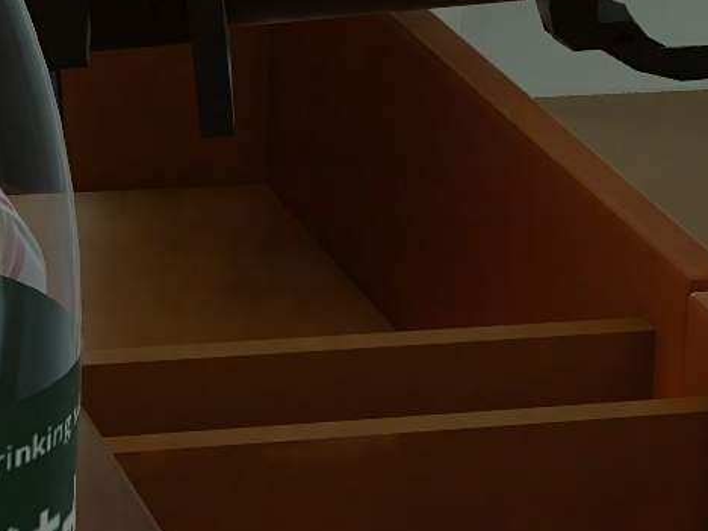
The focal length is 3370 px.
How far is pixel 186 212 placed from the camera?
131.7 cm

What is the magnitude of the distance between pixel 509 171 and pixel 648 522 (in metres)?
0.184

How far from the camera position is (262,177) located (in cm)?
135.2

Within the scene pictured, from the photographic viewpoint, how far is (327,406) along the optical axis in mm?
966

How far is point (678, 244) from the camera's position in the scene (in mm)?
992

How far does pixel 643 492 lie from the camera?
0.941m

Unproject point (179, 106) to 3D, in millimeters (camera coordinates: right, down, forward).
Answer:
(-69, -63, 1329)

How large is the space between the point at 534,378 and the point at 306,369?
71 mm

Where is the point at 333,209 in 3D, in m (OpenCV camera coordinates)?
(-0.008, -0.021, 1.273)

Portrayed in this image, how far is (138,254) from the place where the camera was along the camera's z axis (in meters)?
1.270

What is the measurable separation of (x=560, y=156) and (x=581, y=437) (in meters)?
0.155

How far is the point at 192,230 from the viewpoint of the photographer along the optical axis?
4.259ft

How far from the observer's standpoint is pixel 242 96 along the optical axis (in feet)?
4.384

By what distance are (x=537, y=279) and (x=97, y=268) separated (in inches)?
9.15

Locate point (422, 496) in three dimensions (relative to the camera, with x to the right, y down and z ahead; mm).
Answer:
(19, 63, 918)

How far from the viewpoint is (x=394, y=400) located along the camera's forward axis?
0.972 metres
